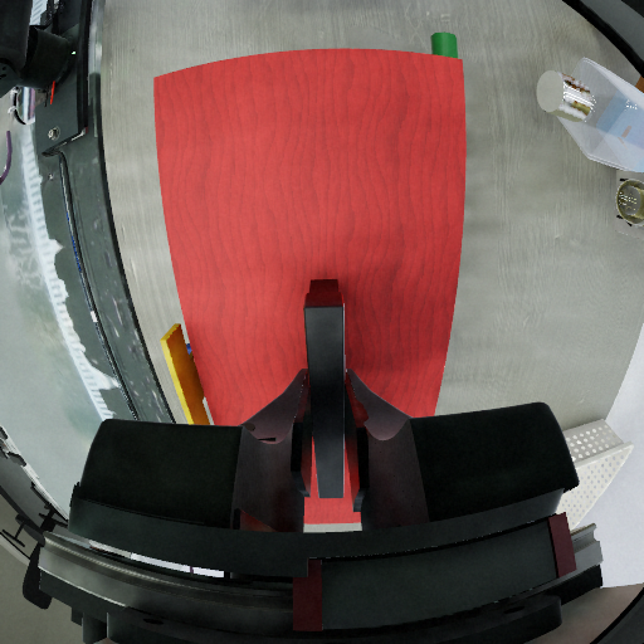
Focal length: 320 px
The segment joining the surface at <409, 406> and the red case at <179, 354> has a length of 12.6 centimetres.
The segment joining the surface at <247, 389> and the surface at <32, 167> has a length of 38.1 centimetres.
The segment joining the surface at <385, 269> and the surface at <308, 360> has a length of 5.3 centimetres.
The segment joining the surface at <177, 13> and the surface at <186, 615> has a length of 39.0 centimetres.
